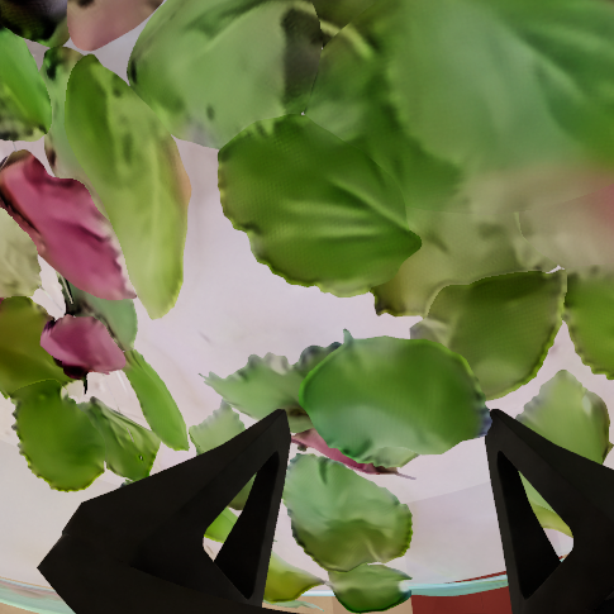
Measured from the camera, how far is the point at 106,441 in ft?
0.706

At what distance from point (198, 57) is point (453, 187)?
0.294 ft

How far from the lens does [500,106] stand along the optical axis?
0.054 metres

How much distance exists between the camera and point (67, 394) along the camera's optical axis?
19.0 centimetres

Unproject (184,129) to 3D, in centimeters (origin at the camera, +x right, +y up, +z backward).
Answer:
(-4.7, 6.3, -11.0)

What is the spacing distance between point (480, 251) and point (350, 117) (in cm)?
5.6

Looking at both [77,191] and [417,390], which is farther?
[77,191]

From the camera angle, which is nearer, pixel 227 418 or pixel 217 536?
pixel 227 418

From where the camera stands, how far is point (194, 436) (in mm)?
178

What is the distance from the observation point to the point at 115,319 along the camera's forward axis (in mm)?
176

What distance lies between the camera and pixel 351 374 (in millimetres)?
100

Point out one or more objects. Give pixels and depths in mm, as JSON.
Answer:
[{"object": "broad green leaf", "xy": [404, 422], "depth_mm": 102}]

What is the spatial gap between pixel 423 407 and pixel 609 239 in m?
0.075

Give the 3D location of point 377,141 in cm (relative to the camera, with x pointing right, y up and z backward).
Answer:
(1.8, 4.5, -8.4)

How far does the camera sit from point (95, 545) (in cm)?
4.0

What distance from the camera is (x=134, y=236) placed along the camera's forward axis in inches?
5.54

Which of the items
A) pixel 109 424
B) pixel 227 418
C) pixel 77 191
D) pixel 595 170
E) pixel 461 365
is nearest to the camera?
pixel 595 170
